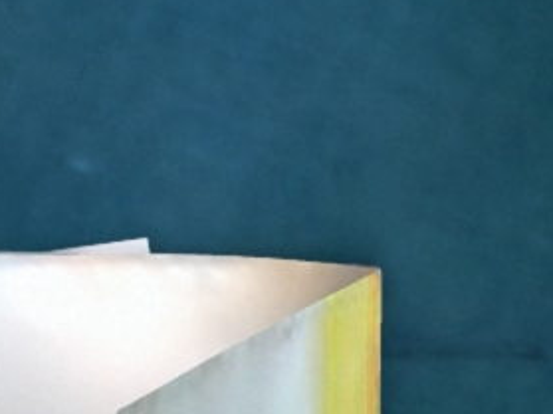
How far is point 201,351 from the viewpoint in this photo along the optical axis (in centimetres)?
30.8

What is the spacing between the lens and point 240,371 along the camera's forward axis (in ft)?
0.713

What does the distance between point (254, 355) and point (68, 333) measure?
103mm

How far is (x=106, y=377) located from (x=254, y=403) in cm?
9.7

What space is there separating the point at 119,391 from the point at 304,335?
8.7cm

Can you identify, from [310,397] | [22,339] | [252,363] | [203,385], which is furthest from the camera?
[22,339]

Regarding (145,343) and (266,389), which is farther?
(145,343)

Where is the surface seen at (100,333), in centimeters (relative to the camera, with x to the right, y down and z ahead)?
(-5.8, 4.2, 30.5)

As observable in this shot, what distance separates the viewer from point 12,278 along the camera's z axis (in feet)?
0.986

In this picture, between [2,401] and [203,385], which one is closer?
[203,385]

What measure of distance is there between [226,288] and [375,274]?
1.92 inches

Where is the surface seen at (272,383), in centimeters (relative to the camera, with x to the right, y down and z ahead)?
(-0.1, 4.5, 23.4)

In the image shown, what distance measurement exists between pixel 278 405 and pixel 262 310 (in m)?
0.070

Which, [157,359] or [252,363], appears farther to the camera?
[157,359]

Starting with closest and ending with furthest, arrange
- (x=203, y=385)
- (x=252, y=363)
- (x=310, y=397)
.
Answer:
(x=203, y=385)
(x=252, y=363)
(x=310, y=397)

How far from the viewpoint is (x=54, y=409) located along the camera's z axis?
309mm

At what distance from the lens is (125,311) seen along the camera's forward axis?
11.98 inches

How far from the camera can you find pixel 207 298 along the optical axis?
30.5 cm

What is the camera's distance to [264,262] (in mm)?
304

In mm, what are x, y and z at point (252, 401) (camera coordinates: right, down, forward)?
(-6, 47, 224)

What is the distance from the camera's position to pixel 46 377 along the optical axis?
1.007 ft

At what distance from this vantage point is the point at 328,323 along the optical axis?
0.266 m
